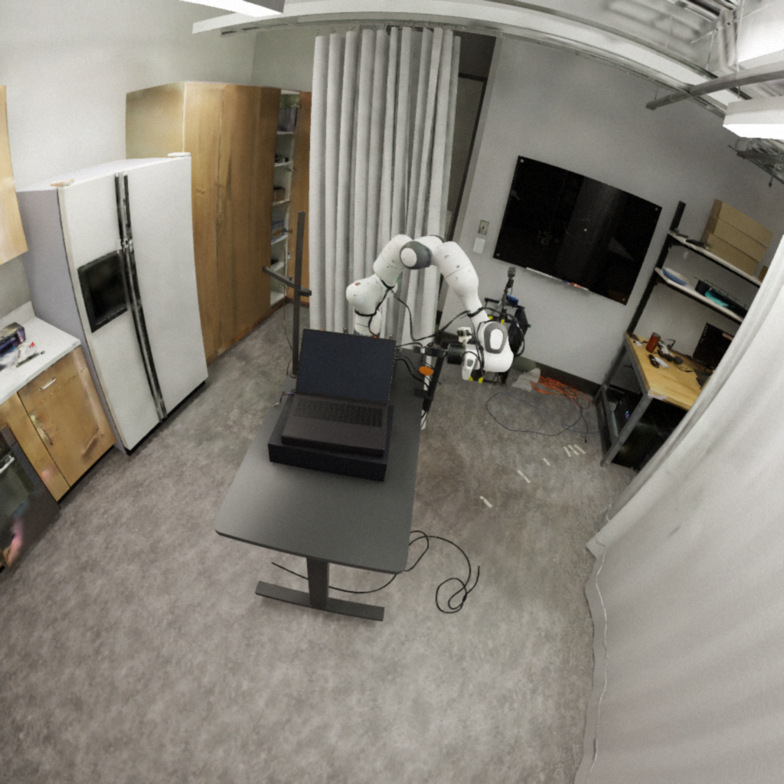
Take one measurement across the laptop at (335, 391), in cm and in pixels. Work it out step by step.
True size ≈ 34.0 cm
Edge pixels: (295, 386), (388, 398)
Size in the image = √((388 − 295)² + (398 − 386)²) = 94 px
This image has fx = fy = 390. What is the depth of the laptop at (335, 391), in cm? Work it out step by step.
Distance from the camera = focal length × true size / size in the image = 390 × 34.0 / 94 = 141.1 cm
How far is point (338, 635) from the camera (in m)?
1.596
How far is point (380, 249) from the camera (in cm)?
208.7
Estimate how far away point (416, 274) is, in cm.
211.6
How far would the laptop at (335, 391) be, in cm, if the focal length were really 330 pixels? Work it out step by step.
Distance from the camera = focal length × true size / size in the image = 330 × 34.0 / 94 = 119.4 cm
